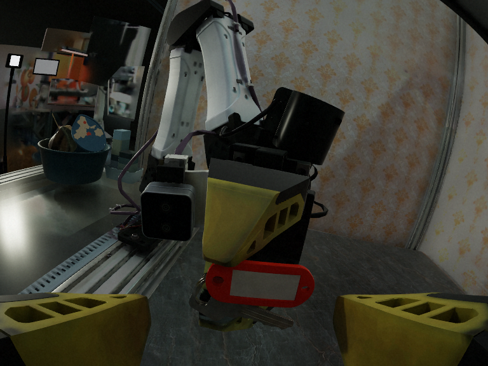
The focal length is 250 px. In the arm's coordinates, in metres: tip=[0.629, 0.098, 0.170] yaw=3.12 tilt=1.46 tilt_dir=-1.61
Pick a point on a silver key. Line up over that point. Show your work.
Silver key: pixel (256, 314)
Spot straight below the gripper: below the image
Offset right in the image ≈ 0.011 m
Offset up in the image ≈ 0.017 m
Image right, in the arm's axes = (cos(yaw), sin(yaw)) = (cos(3.12), sin(3.12)) = (-1.000, 0.022)
Image up, in the arm's axes = (-sin(yaw), cos(yaw)) = (-0.022, -1.000)
Move = offset right * image right + offset up * image up = 0.011 * (-1.000, 0.022) + 0.017 * (-0.022, -1.000) = (-0.011, -0.017) m
Goal = tip + move = (0.629, 0.098) + (-0.011, -0.017) = (0.618, 0.081) m
Distance to move = sqrt((-0.011)^2 + (-0.017)^2) = 0.02025 m
Lined up to begin with (within 0.02 m)? 0.02025 >= 0.02, so no
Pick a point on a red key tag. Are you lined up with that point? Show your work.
Red key tag: pixel (279, 293)
Spot straight below the gripper: below the image
Offset right in the image ≈ 0.018 m
Offset up in the image ≈ 0.016 m
Image right, in the arm's axes = (cos(yaw), sin(yaw)) = (cos(3.12), sin(3.12)) = (-1.000, 0.022)
Image up, in the arm's axes = (-sin(yaw), cos(yaw)) = (-0.022, -1.000)
Move = offset right * image right + offset up * image up = 0.018 * (-1.000, 0.022) + 0.016 * (-0.022, -1.000) = (-0.018, -0.016) m
Goal = tip + move = (0.629, 0.098) + (-0.018, -0.016) = (0.611, 0.082) m
Distance to move = sqrt((-0.018)^2 + (-0.016)^2) = 0.024 m
Lined up (within 0.02 m)? 0.024 >= 0.02, so no
